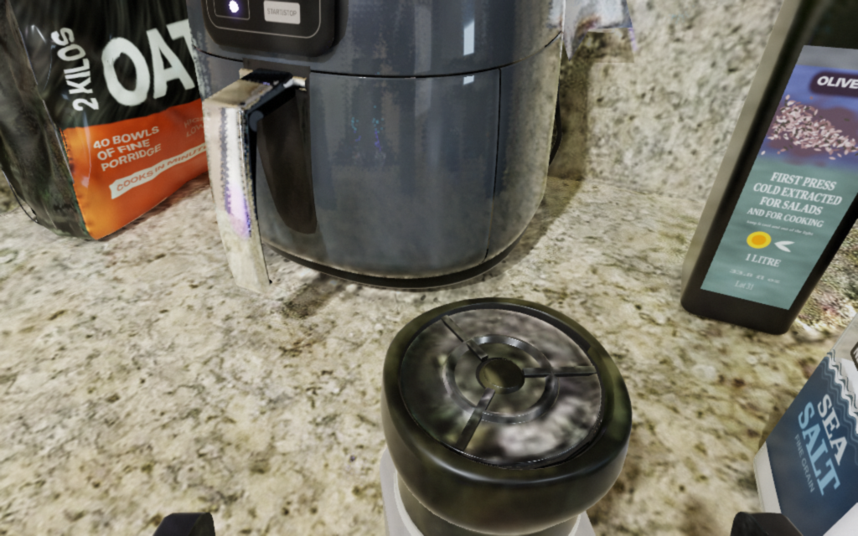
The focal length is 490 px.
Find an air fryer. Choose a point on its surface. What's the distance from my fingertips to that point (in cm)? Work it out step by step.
Where the fingertips would meet: at (466, 500), depth ≈ 9.4 cm
Air fryer: at (378, 179), depth ≈ 30.3 cm
Ahead = object depth − fingertip depth = 30.3 − 9.4 = 20.9 cm
Right of the fingertips ≈ -3.9 cm
Down from the fingertips ≈ -10.0 cm
Total distance = √(ahead² + right² + down²) = √(20.9² + (-3.9)² + (-10.0)²) = 23.5 cm
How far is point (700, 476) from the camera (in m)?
0.26
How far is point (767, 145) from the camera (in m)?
0.28
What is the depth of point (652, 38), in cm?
44.1
